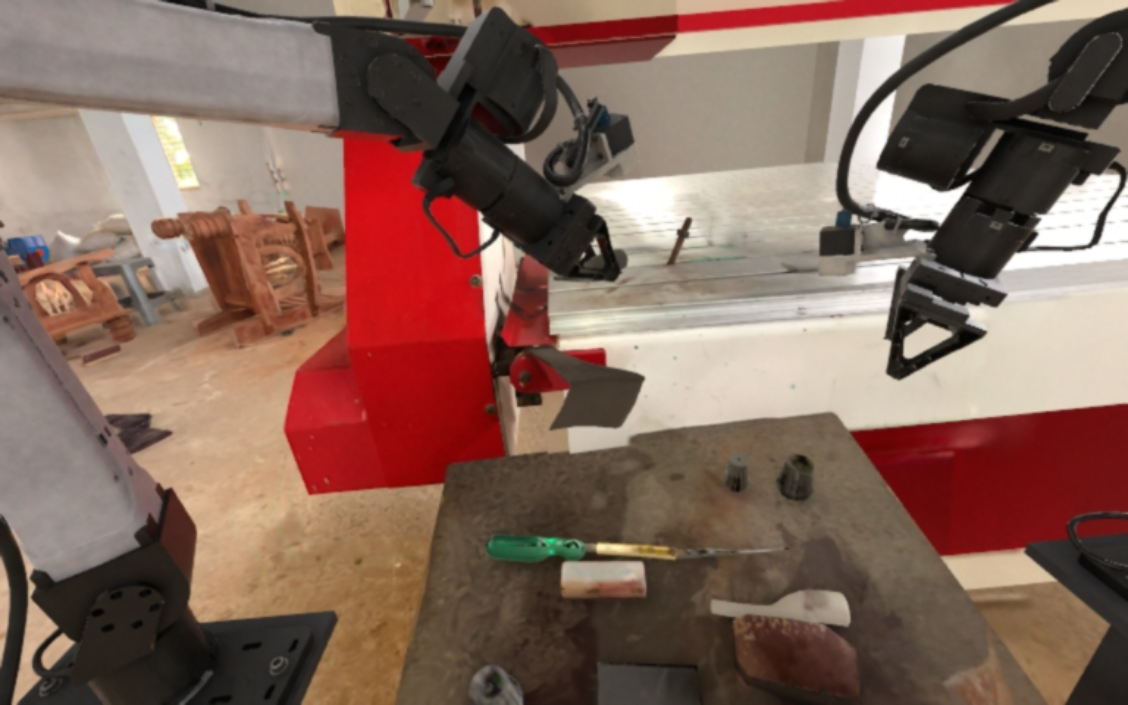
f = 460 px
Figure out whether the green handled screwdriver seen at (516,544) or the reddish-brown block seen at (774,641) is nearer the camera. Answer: reddish-brown block
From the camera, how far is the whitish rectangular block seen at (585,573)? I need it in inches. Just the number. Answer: 20.9
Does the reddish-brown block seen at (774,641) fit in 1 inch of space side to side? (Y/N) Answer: N.
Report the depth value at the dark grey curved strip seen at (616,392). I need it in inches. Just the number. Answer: 21.2
